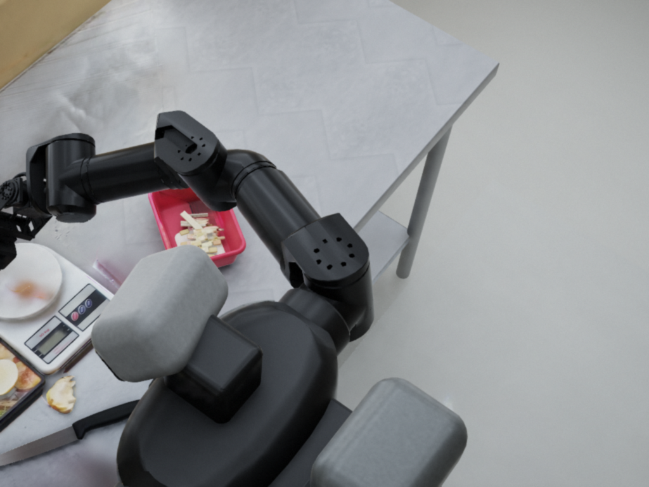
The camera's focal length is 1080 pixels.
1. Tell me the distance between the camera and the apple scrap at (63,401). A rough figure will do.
6 ft
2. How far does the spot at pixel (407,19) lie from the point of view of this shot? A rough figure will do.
8 ft
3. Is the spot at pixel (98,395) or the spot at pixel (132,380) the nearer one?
The spot at pixel (132,380)
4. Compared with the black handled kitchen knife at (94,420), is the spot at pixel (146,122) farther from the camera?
Yep
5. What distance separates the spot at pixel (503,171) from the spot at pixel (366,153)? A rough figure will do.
4 ft
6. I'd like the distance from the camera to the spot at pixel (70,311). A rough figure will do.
6 ft
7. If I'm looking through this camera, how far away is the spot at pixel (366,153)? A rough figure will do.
7 ft
